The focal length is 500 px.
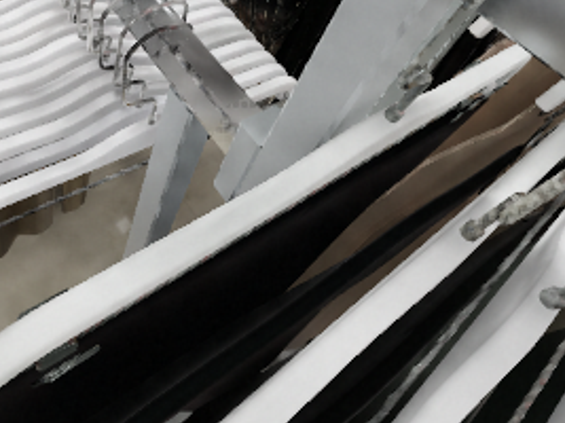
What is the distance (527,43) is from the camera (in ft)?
0.463

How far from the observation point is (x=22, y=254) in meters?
1.427

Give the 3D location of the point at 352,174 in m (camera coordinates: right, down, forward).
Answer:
(0.035, -0.023, 0.282)

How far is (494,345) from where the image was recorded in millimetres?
183

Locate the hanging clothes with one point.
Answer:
[282, 218]

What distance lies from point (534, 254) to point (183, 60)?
18.6 cm

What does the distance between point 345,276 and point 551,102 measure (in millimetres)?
219

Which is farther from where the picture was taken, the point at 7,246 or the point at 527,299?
the point at 7,246

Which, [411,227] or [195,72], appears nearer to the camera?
[195,72]

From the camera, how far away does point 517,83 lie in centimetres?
52.8

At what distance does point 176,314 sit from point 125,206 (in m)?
1.445

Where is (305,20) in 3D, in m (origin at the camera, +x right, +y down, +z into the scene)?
(0.047, -0.415, 1.033)

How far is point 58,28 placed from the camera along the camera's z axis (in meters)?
0.364

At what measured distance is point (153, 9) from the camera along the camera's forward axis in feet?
0.889

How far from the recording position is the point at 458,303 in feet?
0.873

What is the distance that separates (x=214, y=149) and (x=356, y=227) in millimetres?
1347

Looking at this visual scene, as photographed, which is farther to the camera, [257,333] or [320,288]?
[320,288]

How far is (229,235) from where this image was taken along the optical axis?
0.170 meters
